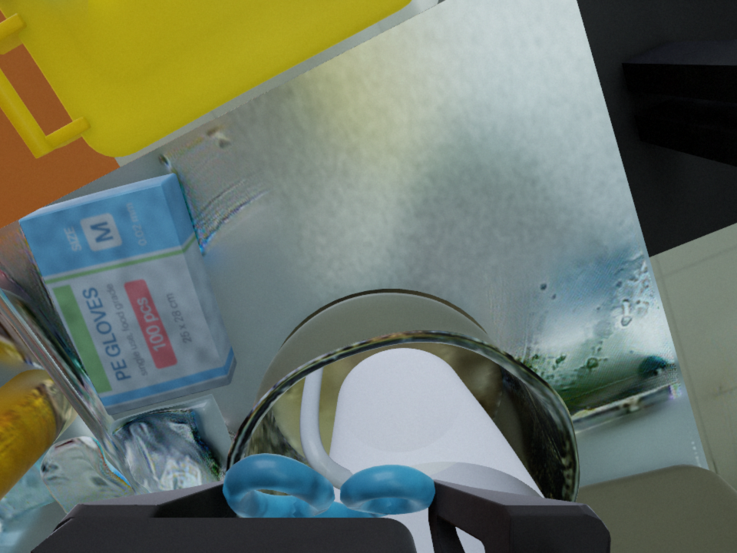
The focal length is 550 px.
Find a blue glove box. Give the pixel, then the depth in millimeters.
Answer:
(162, 333), 415 millimeters

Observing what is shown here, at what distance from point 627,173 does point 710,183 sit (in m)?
0.16

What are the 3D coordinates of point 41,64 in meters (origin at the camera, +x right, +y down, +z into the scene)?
(-0.344, -0.222, 0.562)

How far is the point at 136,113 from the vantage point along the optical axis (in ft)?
1.89

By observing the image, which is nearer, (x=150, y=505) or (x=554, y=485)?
(x=150, y=505)

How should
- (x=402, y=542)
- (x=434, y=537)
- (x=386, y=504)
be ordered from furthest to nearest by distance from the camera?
(x=386, y=504) > (x=434, y=537) > (x=402, y=542)

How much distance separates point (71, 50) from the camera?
55.1cm

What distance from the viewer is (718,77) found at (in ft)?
2.49

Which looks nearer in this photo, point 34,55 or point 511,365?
point 511,365

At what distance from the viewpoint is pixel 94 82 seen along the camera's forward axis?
564 mm

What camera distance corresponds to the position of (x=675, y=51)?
899 mm

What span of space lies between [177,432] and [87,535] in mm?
357

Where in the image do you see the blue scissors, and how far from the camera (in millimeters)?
(378, 489), 158 millimeters

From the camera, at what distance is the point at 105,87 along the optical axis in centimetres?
56.6

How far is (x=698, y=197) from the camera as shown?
1084 millimetres

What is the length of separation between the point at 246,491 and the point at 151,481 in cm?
34.0

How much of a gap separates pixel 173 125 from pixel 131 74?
6.4 cm

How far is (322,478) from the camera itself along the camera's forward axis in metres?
0.16

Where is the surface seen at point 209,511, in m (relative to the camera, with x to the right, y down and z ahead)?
(-0.043, 0.064, 0.147)
